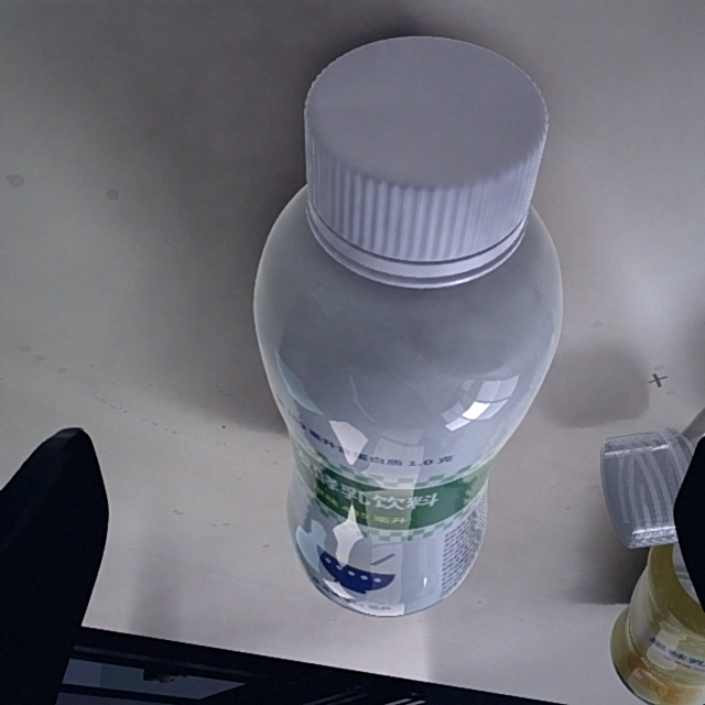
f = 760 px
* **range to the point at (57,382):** 226 mm
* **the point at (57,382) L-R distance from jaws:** 95 mm left
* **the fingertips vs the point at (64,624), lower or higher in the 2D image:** higher
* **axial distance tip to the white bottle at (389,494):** 23 mm
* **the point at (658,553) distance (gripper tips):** 265 mm
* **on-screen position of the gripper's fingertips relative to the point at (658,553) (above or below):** above
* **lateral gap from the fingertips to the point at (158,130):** 47 mm left
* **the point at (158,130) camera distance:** 158 mm
